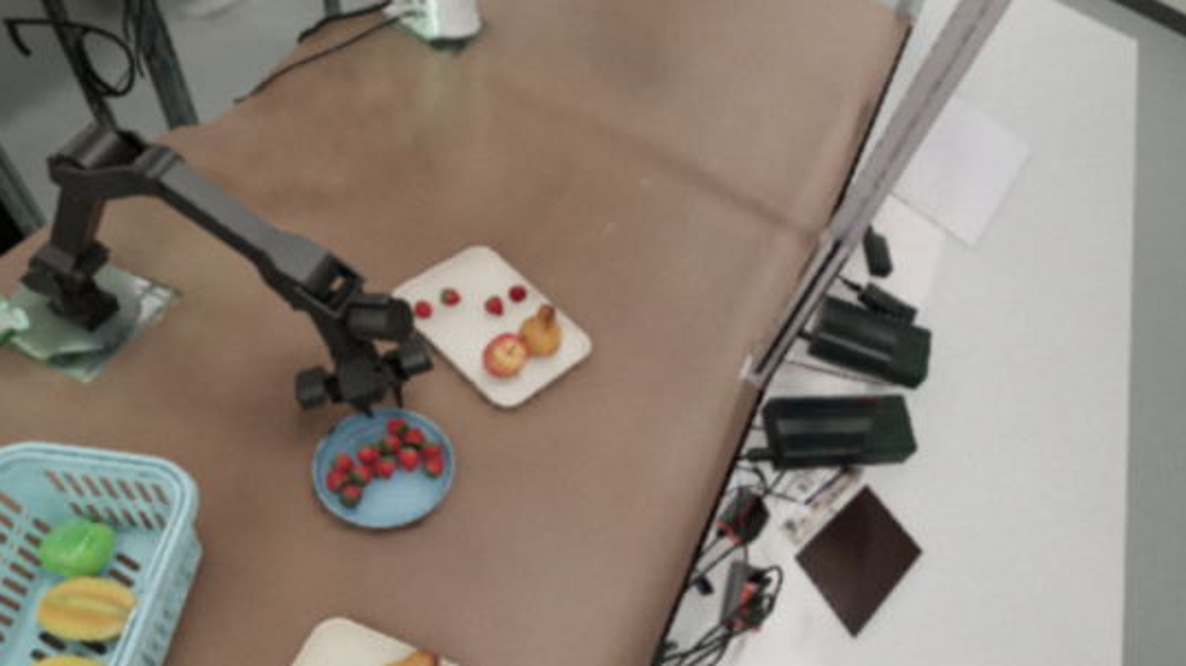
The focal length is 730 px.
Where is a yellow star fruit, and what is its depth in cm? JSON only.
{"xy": [111, 609], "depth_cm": 87.3}
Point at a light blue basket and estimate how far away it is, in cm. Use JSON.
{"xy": [135, 647], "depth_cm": 76.5}
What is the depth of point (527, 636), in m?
1.043
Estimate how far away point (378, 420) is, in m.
1.135
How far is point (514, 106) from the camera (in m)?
1.598
